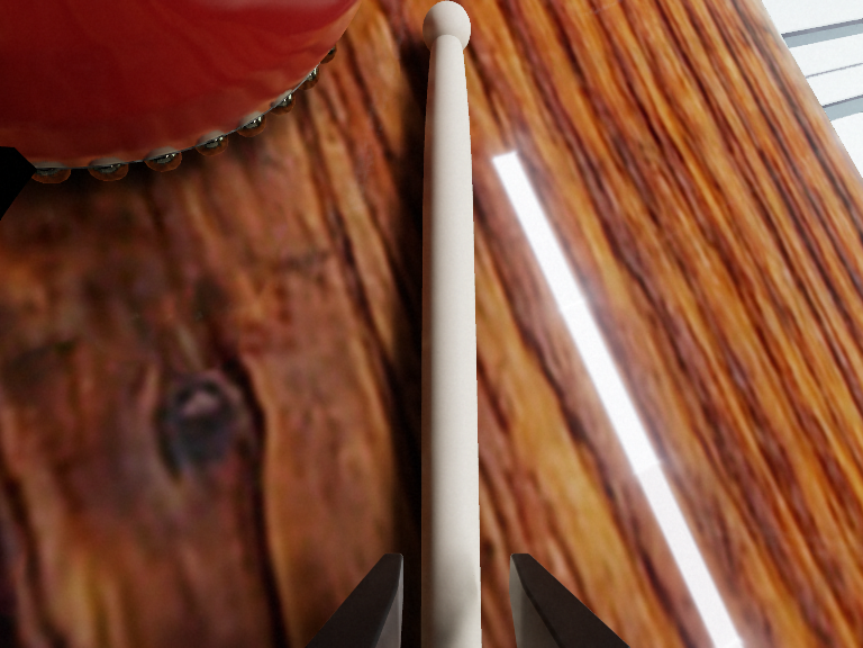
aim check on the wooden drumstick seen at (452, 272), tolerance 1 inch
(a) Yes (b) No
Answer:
(b) No
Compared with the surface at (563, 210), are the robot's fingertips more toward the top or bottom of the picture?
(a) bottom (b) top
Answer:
(a) bottom
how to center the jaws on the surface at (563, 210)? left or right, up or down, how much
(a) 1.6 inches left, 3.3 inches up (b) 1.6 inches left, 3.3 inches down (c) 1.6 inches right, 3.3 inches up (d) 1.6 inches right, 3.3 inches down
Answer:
(c) 1.6 inches right, 3.3 inches up
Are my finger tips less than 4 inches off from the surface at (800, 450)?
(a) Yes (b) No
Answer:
(b) No
